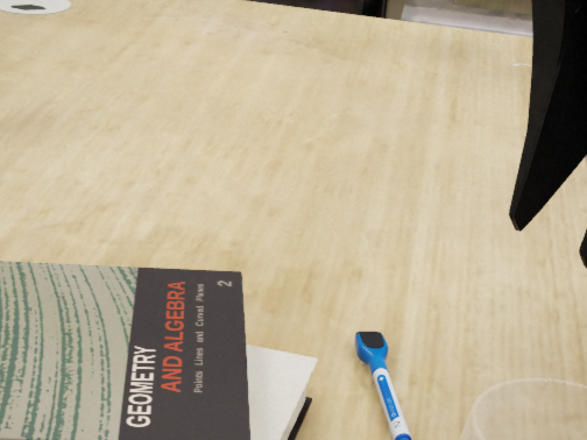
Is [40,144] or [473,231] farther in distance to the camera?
[40,144]

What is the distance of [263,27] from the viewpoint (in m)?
1.489

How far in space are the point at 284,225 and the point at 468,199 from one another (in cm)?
18.2

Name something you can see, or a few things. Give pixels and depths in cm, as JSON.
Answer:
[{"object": "marker pen", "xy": [391, 417], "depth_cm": 72.3}]

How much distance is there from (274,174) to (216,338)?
1.335ft

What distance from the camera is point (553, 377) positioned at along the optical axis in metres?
0.796

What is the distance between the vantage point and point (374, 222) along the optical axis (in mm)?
994

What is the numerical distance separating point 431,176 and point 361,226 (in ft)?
0.459

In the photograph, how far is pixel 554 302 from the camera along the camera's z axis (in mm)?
894

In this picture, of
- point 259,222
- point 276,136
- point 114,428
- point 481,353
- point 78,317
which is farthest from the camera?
point 276,136

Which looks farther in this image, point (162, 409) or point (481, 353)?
point (481, 353)

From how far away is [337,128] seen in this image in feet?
3.902

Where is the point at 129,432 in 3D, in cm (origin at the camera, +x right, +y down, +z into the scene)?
(-8.0, 10.4, 59.1)

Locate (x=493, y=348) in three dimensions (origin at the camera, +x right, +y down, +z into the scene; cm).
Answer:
(13.6, 8.8, 82.3)

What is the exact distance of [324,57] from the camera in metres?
1.398

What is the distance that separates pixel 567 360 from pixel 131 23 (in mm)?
809

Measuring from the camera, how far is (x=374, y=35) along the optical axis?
4.924 ft

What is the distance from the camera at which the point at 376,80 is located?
1.337 meters
